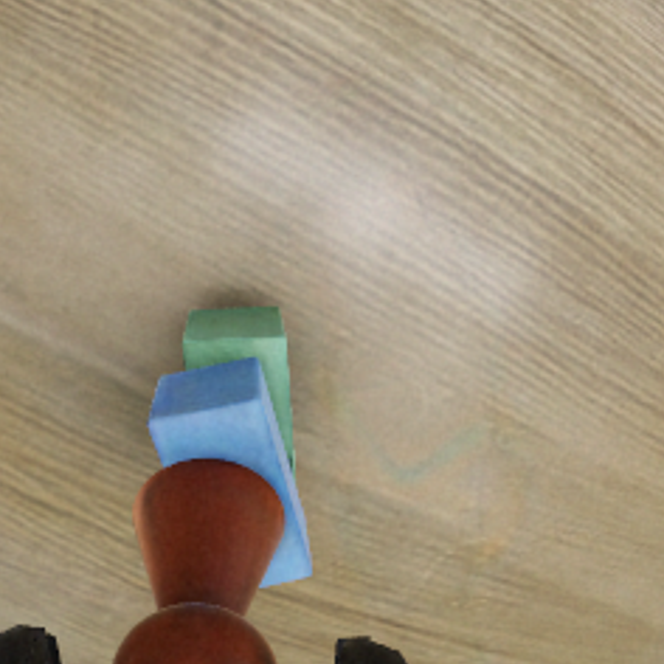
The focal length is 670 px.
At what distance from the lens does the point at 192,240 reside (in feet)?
0.669

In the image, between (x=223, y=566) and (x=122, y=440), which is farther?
(x=122, y=440)

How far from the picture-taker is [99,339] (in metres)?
0.211

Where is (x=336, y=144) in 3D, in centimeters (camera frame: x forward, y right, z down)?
(20.0, 0.2, -5.7)

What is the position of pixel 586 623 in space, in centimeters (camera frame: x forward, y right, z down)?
(29.1, 12.4, 14.2)

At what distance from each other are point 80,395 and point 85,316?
29 millimetres

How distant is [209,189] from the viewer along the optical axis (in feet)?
0.654

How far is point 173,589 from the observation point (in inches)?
5.25

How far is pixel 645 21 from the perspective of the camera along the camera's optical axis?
20.0cm

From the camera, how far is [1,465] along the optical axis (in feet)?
0.731

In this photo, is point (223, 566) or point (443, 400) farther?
point (443, 400)

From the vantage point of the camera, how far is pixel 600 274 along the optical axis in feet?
0.749

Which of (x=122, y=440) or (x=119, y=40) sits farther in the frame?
(x=122, y=440)

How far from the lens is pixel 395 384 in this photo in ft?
0.756

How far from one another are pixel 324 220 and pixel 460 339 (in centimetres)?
6.3

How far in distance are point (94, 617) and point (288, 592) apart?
8.1 cm

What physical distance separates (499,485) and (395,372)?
0.068m
